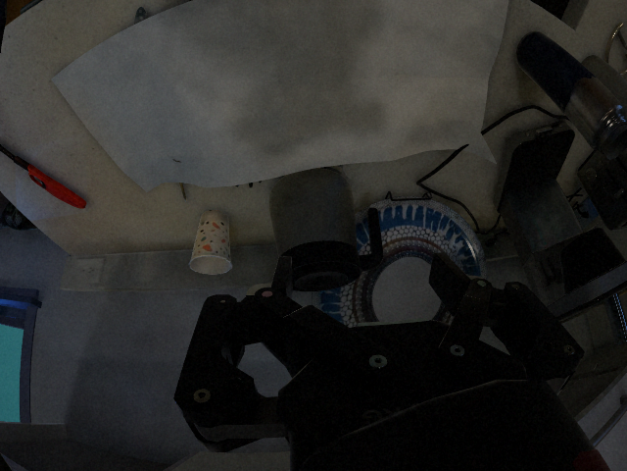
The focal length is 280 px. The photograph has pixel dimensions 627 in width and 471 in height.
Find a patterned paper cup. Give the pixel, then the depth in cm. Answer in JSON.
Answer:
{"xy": [216, 247], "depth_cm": 48.1}

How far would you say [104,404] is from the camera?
1.491 feet

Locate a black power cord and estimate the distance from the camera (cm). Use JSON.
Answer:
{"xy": [450, 158], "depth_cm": 42.3}

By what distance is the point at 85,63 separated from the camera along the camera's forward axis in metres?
0.214

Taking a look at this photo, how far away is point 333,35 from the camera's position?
24.6 centimetres

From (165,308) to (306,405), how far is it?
669 millimetres

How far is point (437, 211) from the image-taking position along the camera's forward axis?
1.858 ft

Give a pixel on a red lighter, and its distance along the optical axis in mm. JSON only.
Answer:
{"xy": [58, 187], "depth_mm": 365}

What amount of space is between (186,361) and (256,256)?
600 millimetres

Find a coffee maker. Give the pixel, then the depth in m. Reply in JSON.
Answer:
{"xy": [522, 204], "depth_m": 0.493}

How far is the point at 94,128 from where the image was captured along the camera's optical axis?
29.5 cm

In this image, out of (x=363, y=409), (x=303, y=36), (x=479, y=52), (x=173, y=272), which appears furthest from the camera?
(x=173, y=272)

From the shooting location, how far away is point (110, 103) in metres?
0.278

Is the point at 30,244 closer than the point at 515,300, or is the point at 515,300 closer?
the point at 515,300

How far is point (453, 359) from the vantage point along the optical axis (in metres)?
0.068

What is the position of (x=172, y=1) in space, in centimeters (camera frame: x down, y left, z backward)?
(-25.0, 15.0, -19.1)

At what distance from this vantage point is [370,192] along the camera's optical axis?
542 mm

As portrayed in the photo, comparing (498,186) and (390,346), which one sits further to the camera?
(498,186)

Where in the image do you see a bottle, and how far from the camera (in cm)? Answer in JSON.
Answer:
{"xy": [578, 84], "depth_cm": 17.7}

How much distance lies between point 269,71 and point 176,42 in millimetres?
116

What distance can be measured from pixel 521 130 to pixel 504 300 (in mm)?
485

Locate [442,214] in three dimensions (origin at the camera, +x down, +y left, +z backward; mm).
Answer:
(-47, -287, -567)
